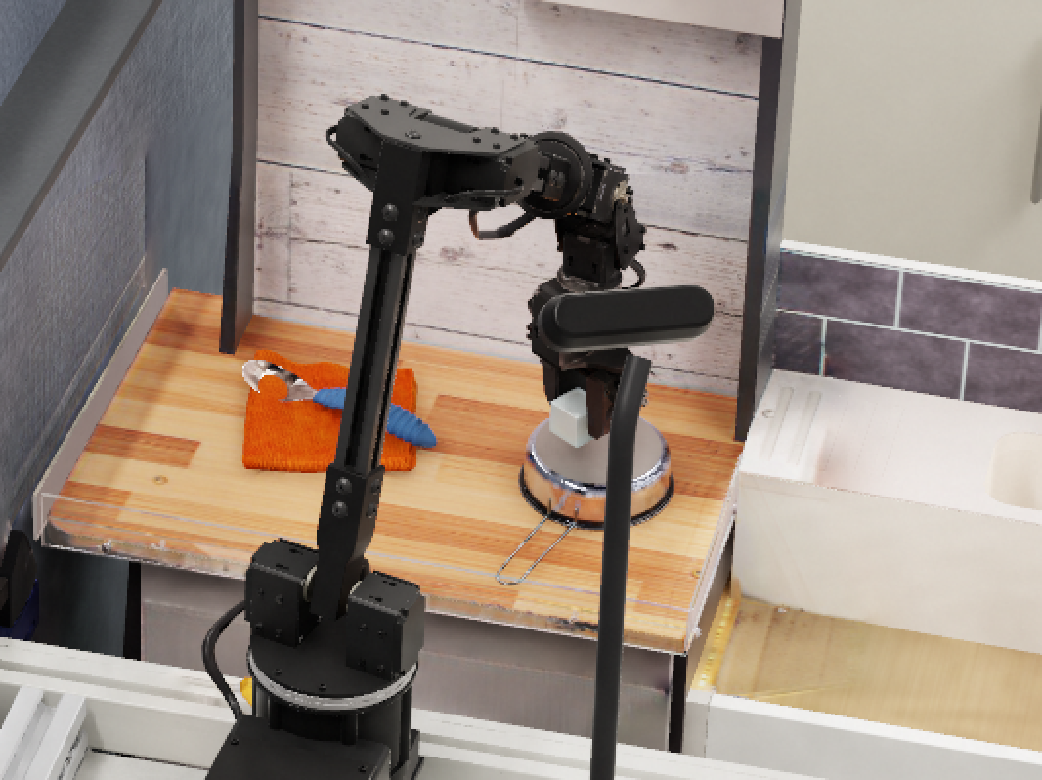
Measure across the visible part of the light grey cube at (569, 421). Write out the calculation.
Actual span ≈ 3.2 cm
Opposite edges: (565, 394), (573, 445)
Span in pixels = √((573 - 565)² + (445 - 394)²) = 52 px
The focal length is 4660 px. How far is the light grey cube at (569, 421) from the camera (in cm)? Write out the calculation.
Distance = focal length × actual span / span in pixels = 4660 × 3.2 / 52 = 286.8 cm
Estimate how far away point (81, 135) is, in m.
2.878
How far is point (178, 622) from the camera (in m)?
2.893
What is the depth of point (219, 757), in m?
2.560
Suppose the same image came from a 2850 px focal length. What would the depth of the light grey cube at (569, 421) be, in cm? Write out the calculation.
Distance = focal length × actual span / span in pixels = 2850 × 3.2 / 52 = 175.4 cm
